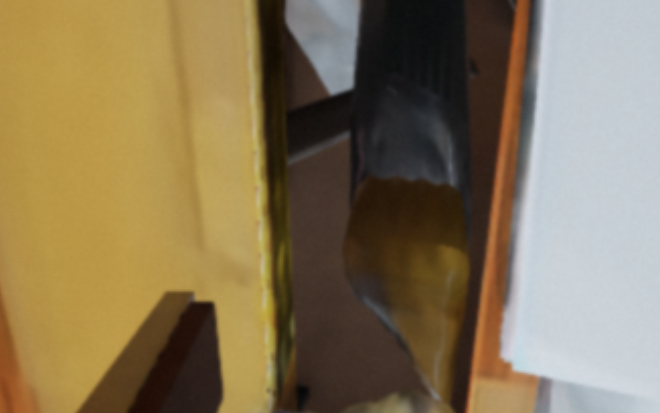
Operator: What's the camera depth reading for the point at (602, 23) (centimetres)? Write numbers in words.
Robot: Eighteen centimetres.
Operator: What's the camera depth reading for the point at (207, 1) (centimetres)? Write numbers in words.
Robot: Twenty-four centimetres.
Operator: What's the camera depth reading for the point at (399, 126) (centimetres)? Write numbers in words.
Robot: Forty-five centimetres.
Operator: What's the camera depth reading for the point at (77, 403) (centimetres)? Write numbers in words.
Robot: Thirty-three centimetres.
